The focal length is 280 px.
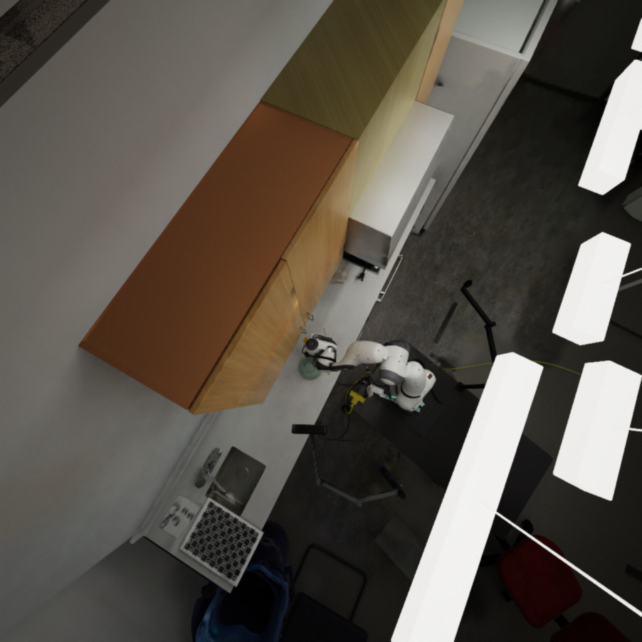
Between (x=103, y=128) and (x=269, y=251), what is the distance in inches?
15.63

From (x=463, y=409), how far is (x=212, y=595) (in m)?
1.938

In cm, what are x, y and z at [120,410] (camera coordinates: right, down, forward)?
(-69.5, 31.0, 96.5)

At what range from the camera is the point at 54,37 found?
0.104 m

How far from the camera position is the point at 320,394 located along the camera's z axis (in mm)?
1879

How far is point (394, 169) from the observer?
1.291 metres

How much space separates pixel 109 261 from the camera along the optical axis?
667 millimetres

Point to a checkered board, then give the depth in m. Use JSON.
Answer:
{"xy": [217, 539], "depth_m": 1.662}

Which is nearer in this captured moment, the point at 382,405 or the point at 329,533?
the point at 382,405

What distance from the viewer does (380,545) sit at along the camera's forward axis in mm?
2062

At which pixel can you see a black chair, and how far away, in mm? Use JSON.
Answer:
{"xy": [307, 614], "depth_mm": 1927}

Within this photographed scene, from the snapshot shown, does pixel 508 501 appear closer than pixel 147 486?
No

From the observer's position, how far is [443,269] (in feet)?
9.937

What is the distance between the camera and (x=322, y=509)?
2.472 metres

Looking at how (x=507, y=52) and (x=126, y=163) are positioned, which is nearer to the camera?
(x=126, y=163)

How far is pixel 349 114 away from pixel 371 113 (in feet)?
0.225

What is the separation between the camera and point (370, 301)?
203.8 cm

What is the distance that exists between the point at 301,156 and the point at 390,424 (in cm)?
162.6

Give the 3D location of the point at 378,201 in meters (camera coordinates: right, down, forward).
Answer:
(0.258, -0.537, 1.250)

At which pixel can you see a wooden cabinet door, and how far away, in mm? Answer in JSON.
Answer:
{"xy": [316, 238], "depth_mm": 911}
